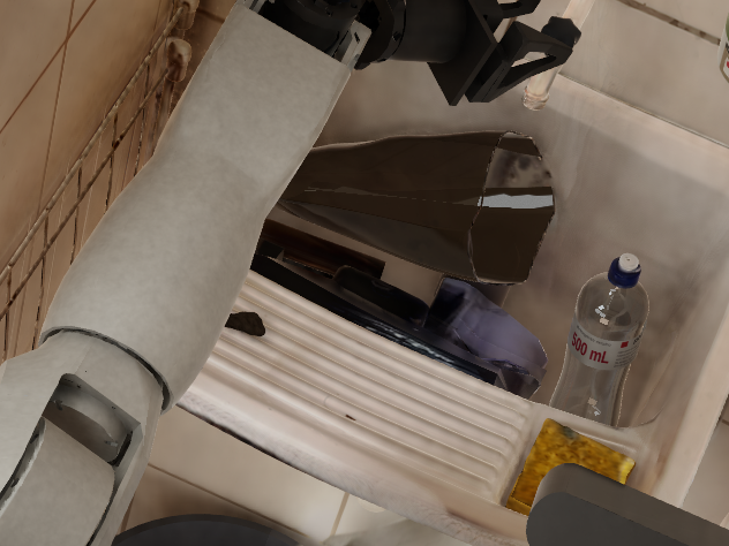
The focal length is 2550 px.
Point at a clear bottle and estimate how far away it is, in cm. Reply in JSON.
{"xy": [596, 351], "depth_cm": 211.3}
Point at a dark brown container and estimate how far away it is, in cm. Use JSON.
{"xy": [443, 179], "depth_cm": 215.1}
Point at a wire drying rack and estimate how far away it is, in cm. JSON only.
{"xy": [179, 12], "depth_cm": 218.9}
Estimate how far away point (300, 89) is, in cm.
169.5
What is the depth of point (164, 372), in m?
1.587
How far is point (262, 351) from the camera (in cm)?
197.1
